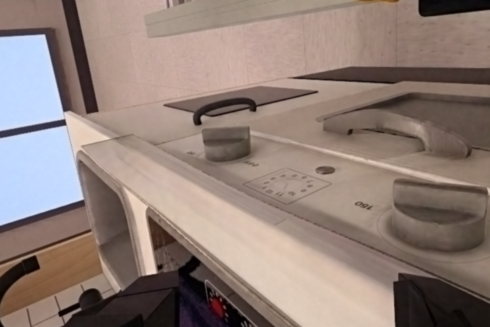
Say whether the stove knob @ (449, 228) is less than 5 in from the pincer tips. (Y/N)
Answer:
Y
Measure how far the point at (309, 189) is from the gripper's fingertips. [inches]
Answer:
approx 5.2 in
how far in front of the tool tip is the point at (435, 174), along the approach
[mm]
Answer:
Close to 123 mm.
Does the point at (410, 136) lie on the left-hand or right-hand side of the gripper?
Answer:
Right, no doubt.
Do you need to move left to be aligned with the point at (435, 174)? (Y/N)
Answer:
N
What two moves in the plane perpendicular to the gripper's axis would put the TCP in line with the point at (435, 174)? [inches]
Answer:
It's 3.7 in right and 1.1 in up.
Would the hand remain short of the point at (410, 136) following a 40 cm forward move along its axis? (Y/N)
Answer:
N
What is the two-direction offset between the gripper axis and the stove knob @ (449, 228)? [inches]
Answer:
Move 2.7 in right and 0.4 in up.
